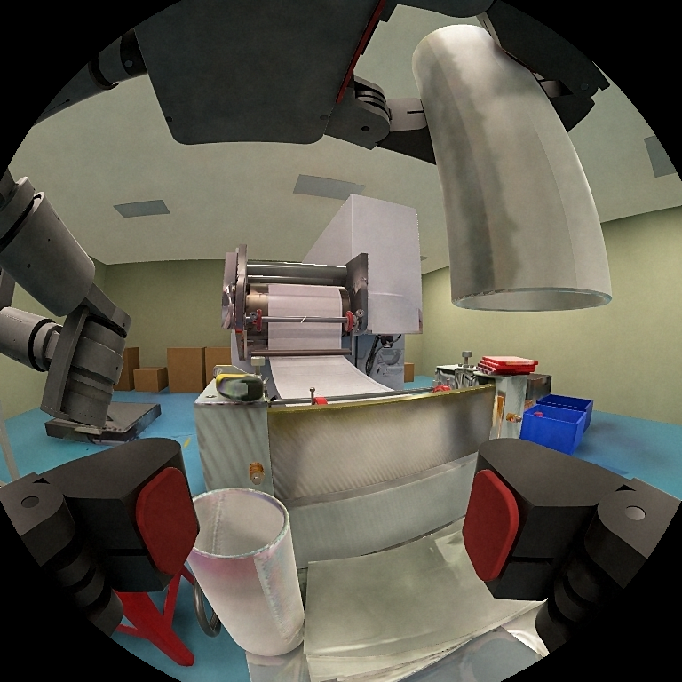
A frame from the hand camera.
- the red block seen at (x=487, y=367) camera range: 0.394 m.
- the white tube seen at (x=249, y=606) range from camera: 0.106 m.
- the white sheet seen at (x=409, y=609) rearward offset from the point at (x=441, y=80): 0.080 m.
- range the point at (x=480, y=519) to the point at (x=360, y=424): 0.238 m.
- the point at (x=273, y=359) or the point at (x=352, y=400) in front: The point at (x=352, y=400).
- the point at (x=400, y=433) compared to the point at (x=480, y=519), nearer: The point at (x=480, y=519).
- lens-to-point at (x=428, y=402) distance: 0.326 m.
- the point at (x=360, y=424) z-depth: 0.292 m.
